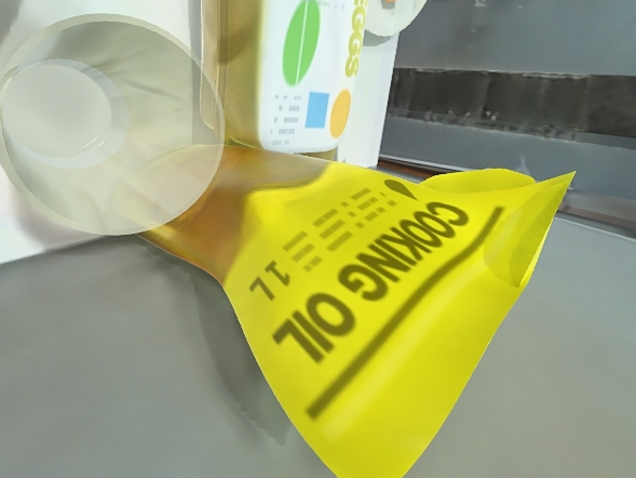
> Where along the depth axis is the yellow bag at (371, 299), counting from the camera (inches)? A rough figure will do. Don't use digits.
Five inches
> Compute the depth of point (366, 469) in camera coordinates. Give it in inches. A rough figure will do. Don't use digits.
Four inches
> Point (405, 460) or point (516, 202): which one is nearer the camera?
Point (405, 460)
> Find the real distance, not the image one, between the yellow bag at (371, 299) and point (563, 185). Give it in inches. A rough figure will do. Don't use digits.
Four inches
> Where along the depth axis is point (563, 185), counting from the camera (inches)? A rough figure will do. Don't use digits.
Six inches
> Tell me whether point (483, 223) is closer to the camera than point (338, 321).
No
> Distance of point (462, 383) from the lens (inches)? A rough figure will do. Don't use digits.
Four inches
